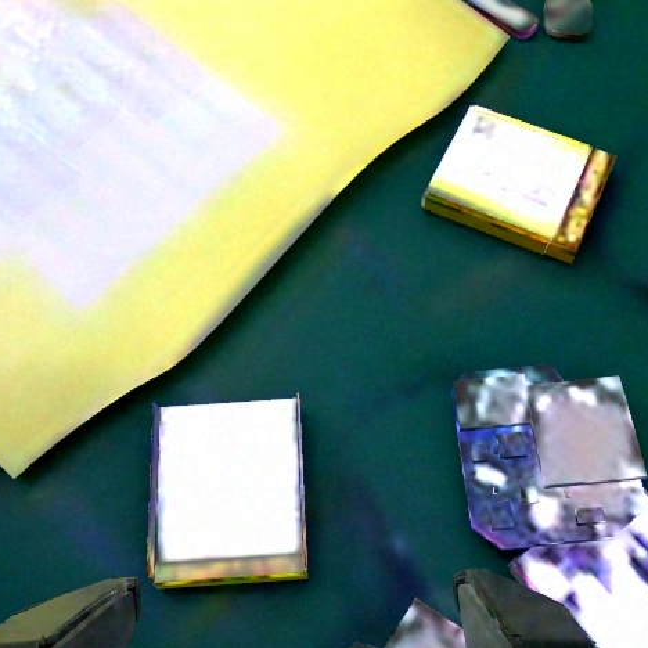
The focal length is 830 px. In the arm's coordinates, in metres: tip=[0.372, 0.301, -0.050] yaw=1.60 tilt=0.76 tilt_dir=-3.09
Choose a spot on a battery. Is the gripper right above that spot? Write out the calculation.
Battery: at (216, 457)
Where the gripper would land: (315, 632)
Error right in the picture ≈ -0.018 m
Error up in the picture ≈ 0.030 m
Picture right, in the arm's axes = (cos(yaw), sin(yaw)) = (cos(1.60), sin(1.60)) = (-0.029, 1.000)
Picture up, in the arm's axes = (-sin(yaw), cos(yaw)) = (-1.000, -0.029)
Move = error right × picture right + error up × picture up = -0.018 × (-0.029, 1.000) + 0.030 × (-1.000, -0.029) = (-0.029, -0.019) m
Goal = tip + move = (0.372, 0.301) + (-0.029, -0.019) = (0.343, 0.282) m
Length of the move = √((-0.029)² + (-0.019)²) = 0.035 m
Lined up (within 0.02 m)? 0.035 ≥ 0.02, so no
